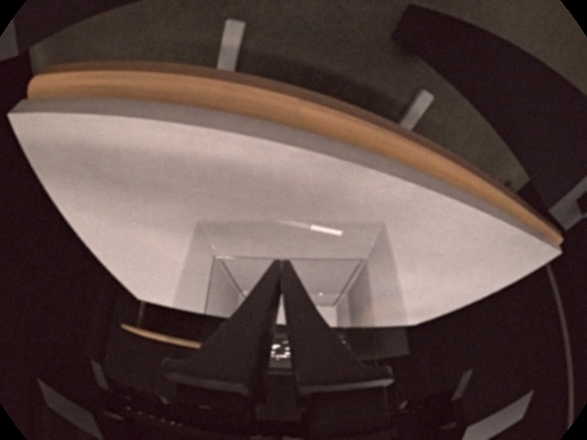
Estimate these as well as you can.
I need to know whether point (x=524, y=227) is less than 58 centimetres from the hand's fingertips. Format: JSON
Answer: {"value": true}
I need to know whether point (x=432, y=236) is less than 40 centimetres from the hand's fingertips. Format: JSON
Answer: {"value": true}
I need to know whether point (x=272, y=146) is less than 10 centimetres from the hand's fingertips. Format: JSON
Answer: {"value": true}
